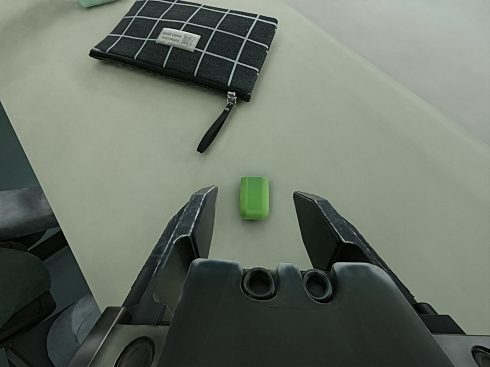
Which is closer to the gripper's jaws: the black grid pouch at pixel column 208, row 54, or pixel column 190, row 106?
Pixel column 190, row 106.
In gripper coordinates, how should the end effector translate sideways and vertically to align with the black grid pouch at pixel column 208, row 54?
Left by 5.3 cm and up by 9.8 cm.
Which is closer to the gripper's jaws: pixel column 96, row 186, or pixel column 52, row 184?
Pixel column 96, row 186.
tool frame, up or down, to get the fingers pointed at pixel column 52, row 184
Down.
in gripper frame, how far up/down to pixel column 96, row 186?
Down by 2.3 cm.
